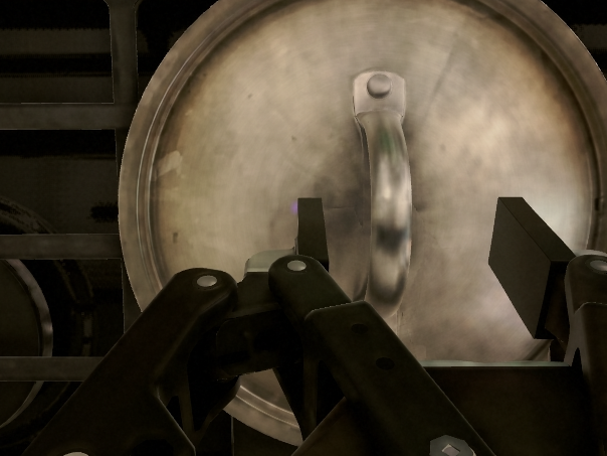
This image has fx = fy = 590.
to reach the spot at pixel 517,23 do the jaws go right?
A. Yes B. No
A
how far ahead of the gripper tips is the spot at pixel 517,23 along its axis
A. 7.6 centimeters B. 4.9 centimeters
A
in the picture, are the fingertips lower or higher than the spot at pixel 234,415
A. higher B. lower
A
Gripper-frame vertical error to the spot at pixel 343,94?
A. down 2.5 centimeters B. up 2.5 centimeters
B
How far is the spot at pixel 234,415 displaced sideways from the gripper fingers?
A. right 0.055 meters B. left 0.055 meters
B
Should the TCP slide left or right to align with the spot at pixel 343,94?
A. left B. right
A
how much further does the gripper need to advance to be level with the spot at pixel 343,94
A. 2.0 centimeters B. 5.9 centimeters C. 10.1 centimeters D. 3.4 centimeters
B
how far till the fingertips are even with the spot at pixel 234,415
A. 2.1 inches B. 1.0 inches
B
